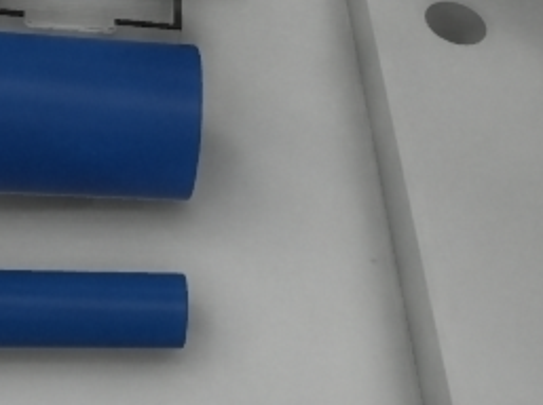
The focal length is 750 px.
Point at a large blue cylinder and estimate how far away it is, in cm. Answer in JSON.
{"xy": [43, 108], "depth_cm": 14.3}
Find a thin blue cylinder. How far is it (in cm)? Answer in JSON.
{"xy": [17, 315], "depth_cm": 13.6}
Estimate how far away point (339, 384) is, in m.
0.15
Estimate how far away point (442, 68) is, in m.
0.19
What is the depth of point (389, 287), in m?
0.17
